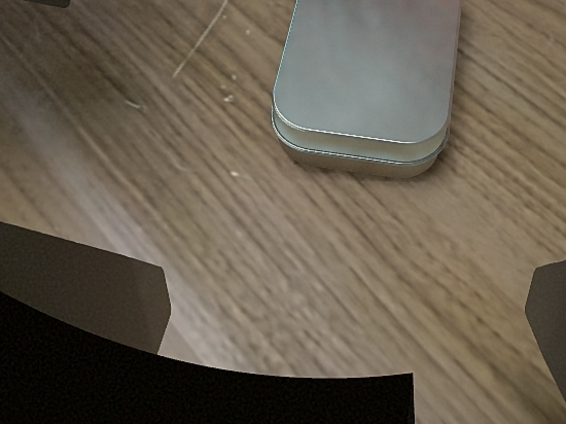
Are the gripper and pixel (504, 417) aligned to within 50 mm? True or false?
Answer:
False.
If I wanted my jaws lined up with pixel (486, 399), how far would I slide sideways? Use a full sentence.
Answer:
The off-center distance of pixel (486, 399) from the gripper centerline is 43 mm to the right.
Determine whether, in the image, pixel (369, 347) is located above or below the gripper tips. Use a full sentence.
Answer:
Pixel (369, 347) appears below the gripper tips in the image.
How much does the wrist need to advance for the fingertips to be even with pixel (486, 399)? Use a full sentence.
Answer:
Moving straight along its axis, the tool tip reaches the level of pixel (486, 399) after 24 mm.
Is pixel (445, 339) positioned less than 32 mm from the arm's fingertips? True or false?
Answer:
False.
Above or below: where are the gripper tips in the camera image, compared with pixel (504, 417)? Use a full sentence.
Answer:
In the camera image, the gripper tips are above pixel (504, 417).
